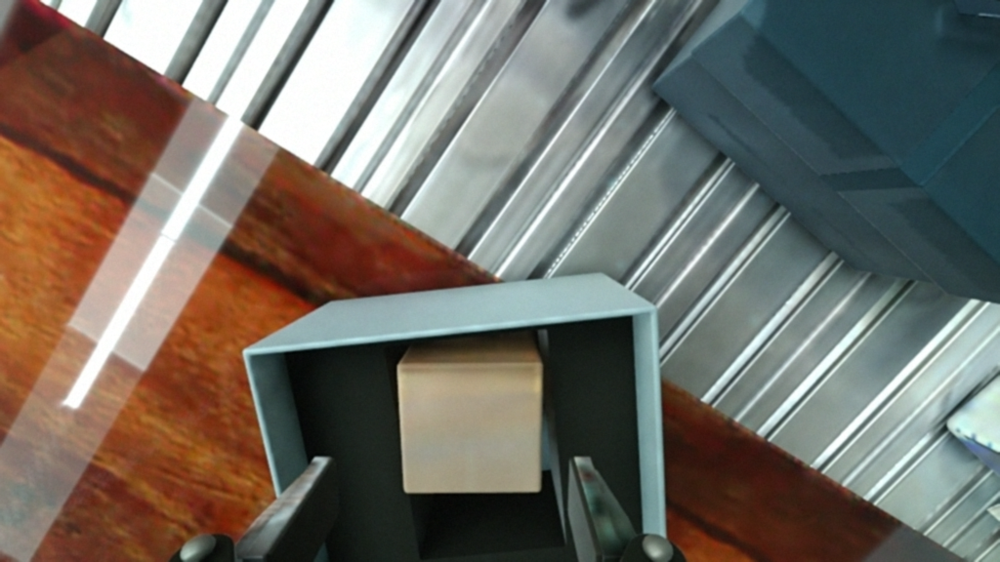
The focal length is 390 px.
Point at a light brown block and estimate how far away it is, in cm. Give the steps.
Position in the image: (464, 447)
Edge pixels: (400, 416), (541, 410)
Size in the image = √((541 − 400)² + (416 − 410)²) = 141 px
Real size ≈ 5.5 cm
Distance = focal length × real size / size in the image = 390 × 5.5 / 141 = 15.2 cm
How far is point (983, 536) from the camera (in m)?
0.238
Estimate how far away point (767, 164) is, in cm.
17.8
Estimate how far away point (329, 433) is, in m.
0.164
